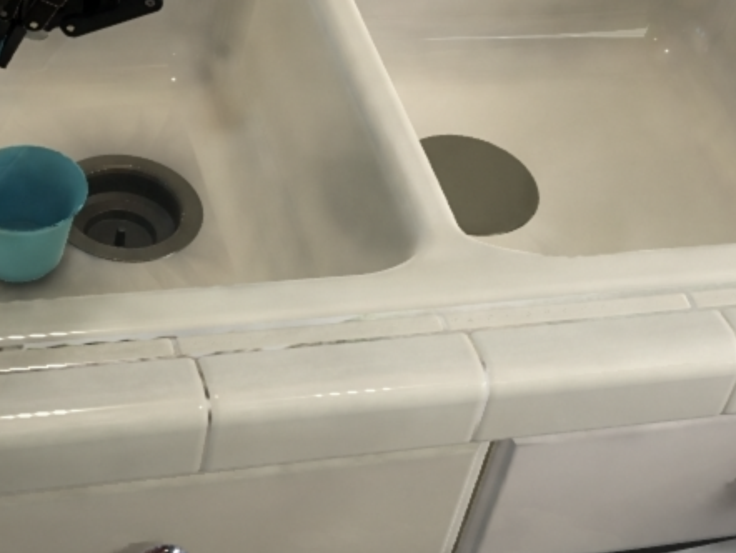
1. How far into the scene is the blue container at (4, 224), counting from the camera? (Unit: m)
1.35 m.
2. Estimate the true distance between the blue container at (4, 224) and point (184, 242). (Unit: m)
0.13 m.
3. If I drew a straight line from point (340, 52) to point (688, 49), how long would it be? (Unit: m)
0.44 m.
